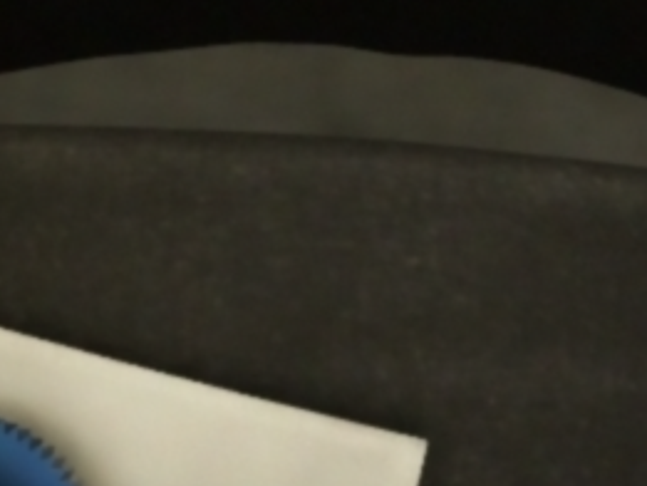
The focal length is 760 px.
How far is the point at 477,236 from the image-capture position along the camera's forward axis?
177 millimetres

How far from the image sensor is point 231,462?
0.501ft

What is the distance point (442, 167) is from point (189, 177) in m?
0.060

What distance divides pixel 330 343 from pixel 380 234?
1.10 inches

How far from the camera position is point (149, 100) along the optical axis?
977mm

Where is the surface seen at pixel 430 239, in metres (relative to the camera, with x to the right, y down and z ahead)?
(0.025, -0.001, 0.176)

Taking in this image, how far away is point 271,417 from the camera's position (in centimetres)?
15.6

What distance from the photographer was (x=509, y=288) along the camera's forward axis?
0.175 meters

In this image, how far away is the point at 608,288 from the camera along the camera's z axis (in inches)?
6.99

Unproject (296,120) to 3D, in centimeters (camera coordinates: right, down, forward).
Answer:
(-3.5, -16.2, 99.1)

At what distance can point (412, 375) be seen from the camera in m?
0.168

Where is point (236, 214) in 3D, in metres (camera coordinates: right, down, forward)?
(-0.020, -0.007, 0.173)

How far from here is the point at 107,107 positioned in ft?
3.179

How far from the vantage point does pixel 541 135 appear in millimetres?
1026
